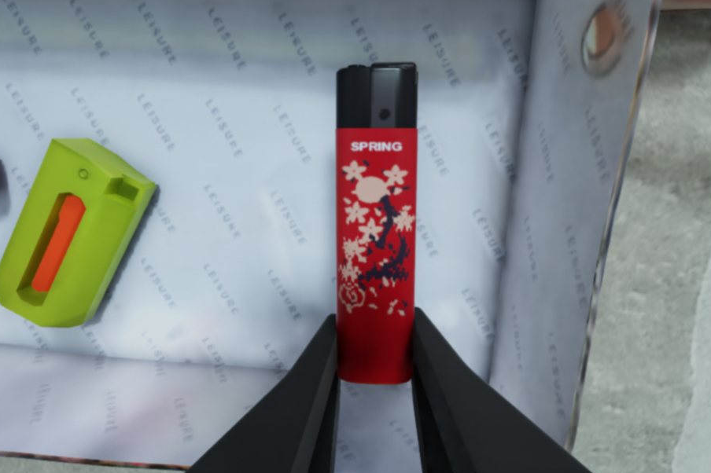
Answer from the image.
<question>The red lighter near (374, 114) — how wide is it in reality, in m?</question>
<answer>0.020m</answer>
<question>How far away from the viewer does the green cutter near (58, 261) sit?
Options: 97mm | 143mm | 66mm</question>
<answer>143mm</answer>
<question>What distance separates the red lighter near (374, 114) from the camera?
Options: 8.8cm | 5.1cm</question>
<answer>8.8cm</answer>
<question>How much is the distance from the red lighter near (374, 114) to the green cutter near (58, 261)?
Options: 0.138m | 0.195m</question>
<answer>0.138m</answer>
